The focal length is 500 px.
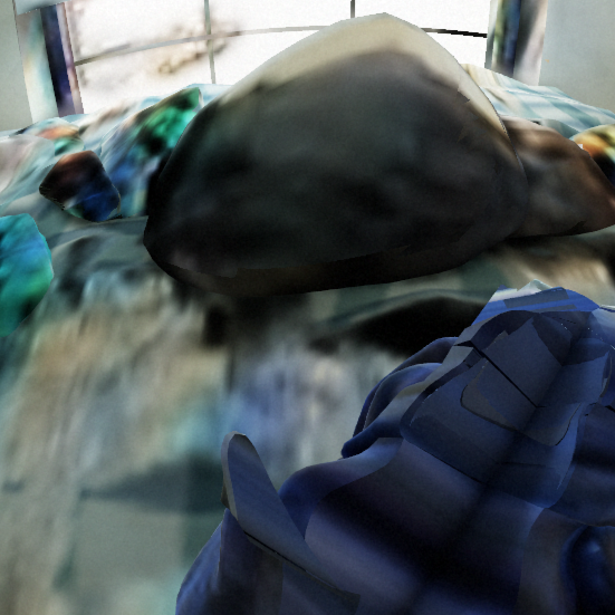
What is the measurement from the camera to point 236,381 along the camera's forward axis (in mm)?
335

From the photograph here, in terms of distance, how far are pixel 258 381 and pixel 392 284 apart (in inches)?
5.53

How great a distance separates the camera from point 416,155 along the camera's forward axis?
0.408 metres

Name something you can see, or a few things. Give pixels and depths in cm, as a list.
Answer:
- dark clothing (393, 124): 40.7 cm
- blue laundry (493, 531): 9.8 cm

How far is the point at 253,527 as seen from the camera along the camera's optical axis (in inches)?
3.97

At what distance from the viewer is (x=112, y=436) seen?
30.5 cm

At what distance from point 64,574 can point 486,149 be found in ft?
1.489

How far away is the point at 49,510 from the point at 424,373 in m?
0.237

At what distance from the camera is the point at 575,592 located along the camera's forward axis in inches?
3.47

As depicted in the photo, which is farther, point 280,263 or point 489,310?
point 280,263

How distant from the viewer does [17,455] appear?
28.6 centimetres

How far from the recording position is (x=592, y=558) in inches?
3.28

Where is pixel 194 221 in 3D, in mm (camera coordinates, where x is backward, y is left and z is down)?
(-414, 94, -73)

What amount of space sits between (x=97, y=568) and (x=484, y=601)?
0.217 meters

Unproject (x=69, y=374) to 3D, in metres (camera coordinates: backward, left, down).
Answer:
(-0.345, 0.177, 0.043)

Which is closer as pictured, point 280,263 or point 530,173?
point 280,263

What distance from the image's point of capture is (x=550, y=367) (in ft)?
0.415

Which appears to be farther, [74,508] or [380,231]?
[380,231]
